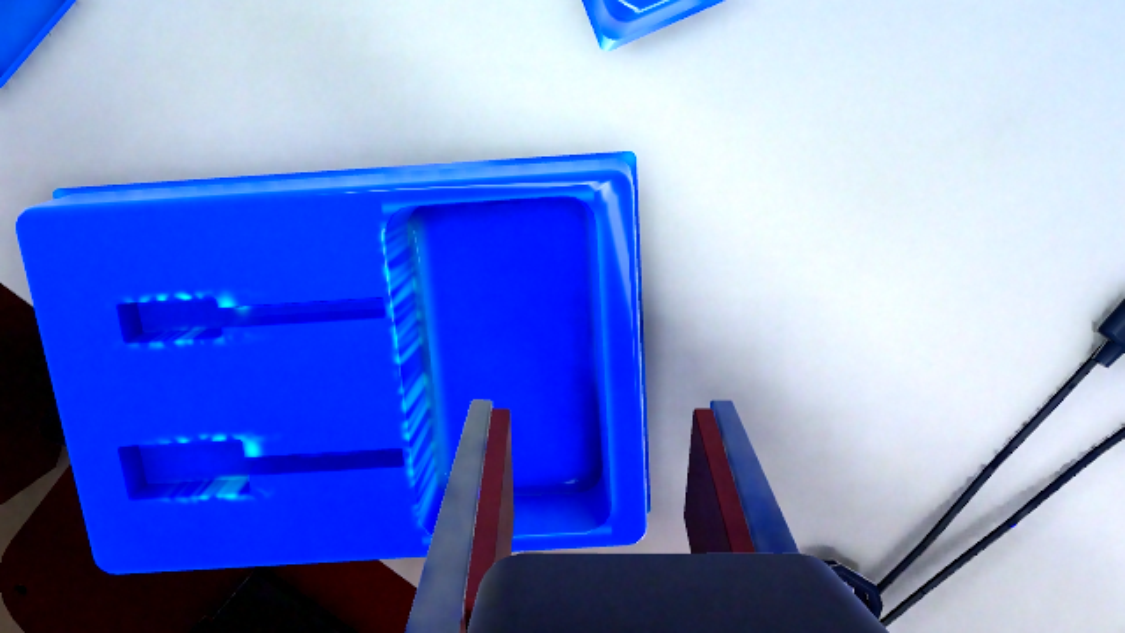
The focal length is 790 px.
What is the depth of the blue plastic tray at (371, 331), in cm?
19.0
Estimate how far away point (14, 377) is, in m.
0.850
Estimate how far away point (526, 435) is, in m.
0.216
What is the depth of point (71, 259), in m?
0.182
